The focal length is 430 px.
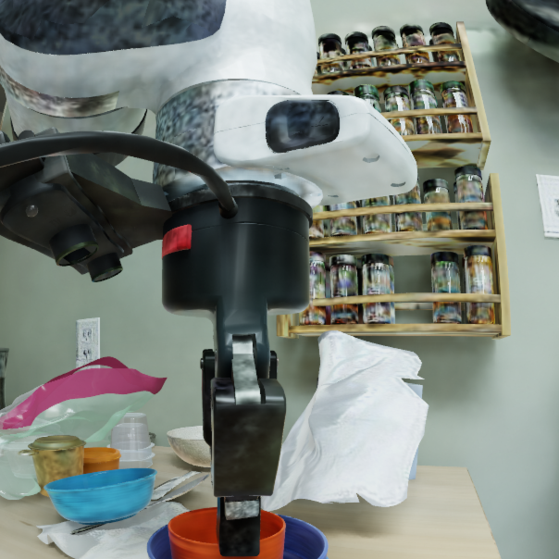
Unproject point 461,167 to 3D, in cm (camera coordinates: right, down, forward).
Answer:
(25.7, -17.3, 57.3)

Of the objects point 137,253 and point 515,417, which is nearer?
point 515,417

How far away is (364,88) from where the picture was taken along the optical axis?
2.119 ft

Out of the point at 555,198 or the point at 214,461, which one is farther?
the point at 555,198

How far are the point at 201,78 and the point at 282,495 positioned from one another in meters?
0.332

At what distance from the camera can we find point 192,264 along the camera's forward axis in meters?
0.182

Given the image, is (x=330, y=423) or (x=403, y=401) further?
(x=403, y=401)

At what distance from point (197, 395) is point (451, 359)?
44.4 centimetres

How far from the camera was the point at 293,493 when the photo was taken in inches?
13.05

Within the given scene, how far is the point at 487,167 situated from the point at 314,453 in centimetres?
56.2

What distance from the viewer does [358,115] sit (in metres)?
0.151

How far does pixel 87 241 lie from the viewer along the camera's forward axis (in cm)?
16.9

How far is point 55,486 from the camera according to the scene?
35.2 cm

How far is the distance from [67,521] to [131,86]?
14.59 inches

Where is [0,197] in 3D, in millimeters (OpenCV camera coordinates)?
(-91, -33, 122)

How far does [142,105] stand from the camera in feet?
0.712

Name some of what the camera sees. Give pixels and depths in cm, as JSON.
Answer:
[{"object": "white crumpled sheet", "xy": [377, 444], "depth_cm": 35.6}, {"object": "hanging pan", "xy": [525, 3], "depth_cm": 51.8}, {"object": "light blue bowl", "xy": [107, 503], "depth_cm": 30.7}]

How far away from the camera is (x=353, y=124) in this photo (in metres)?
0.152
